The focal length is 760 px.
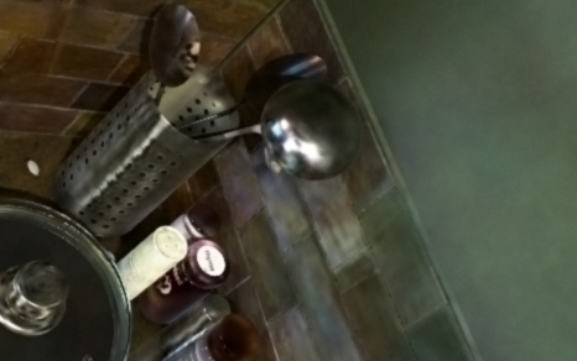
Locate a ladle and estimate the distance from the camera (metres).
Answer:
(297, 137), 0.590 metres

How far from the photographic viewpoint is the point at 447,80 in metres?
0.605

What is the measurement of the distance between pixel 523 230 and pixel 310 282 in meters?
0.215

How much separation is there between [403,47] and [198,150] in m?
0.201

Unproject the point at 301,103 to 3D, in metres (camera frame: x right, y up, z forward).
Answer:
(0.011, 0.061, 0.599)

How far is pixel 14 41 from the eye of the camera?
2.148 ft

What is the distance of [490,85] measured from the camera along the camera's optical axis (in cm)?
57.6

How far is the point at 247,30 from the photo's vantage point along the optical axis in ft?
2.481

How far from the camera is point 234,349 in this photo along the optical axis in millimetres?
680

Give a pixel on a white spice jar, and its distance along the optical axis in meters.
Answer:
(140,262), 0.716 meters

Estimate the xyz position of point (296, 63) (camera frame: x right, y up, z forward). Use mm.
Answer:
(8, 104, 672)

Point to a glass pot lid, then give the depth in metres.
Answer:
(19, 276), 0.611 metres

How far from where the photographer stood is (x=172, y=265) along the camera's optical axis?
714 millimetres

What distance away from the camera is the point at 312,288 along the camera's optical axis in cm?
69.2

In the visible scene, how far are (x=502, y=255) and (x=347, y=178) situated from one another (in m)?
0.159

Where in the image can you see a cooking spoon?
(178, 64)

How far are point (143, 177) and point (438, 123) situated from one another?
0.904 feet

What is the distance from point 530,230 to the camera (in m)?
0.549
